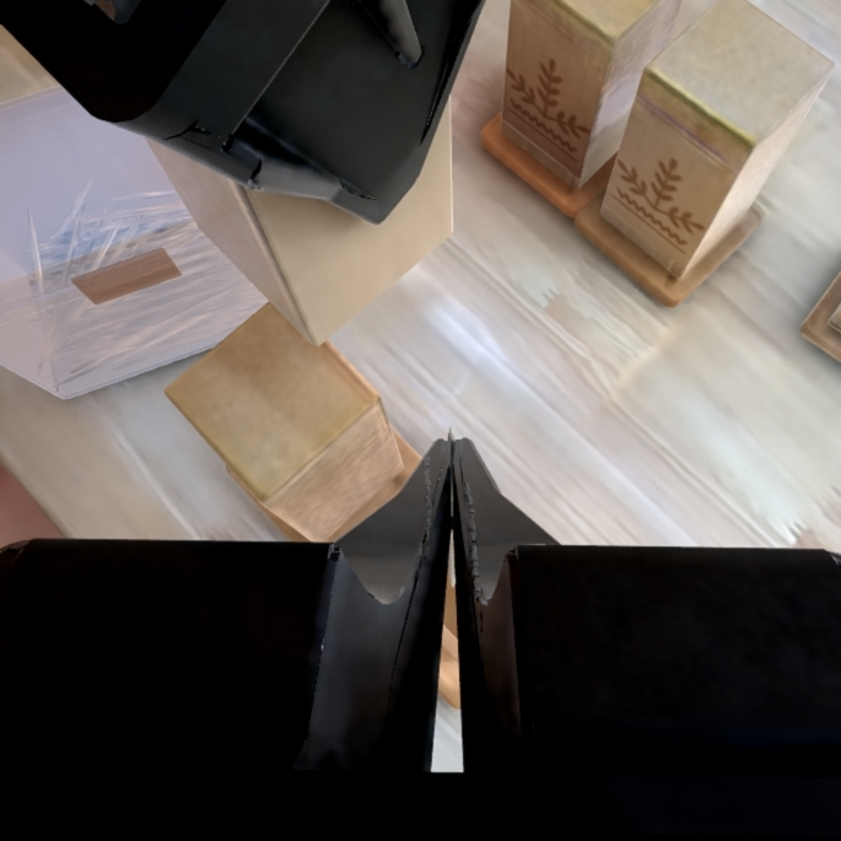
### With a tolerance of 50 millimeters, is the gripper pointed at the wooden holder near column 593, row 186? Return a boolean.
False

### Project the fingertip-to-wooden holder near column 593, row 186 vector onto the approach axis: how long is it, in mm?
177 millimeters

